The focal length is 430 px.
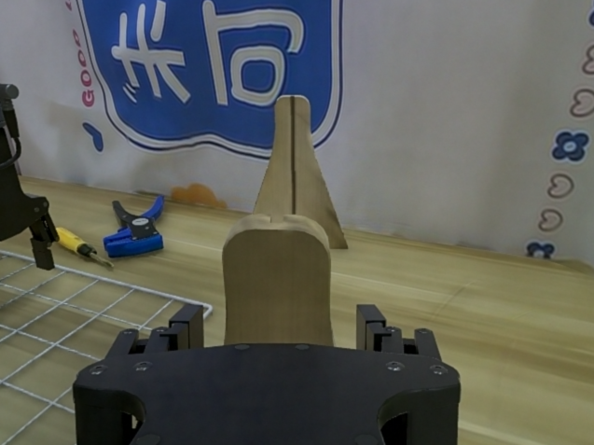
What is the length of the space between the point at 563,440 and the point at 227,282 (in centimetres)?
27.5

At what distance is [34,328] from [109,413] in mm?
374

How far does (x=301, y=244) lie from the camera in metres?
0.152

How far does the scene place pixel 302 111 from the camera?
476mm

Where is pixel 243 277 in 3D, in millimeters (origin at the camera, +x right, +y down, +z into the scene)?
(-20, 21, 159)

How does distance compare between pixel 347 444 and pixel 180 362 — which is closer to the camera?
pixel 347 444

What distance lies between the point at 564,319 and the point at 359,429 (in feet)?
1.385

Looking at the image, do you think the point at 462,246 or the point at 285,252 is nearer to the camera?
the point at 285,252

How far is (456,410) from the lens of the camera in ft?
0.304

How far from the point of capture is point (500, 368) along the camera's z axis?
35.2 centimetres

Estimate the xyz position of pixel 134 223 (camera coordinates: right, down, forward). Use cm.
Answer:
(-21.5, 0.1, 56.5)

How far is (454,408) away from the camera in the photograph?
9.2cm

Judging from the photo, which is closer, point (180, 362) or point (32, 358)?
point (180, 362)

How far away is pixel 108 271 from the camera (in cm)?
49.4

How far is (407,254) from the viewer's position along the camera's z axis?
0.533 meters

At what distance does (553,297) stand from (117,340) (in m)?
0.454

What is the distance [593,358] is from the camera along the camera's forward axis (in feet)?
1.188
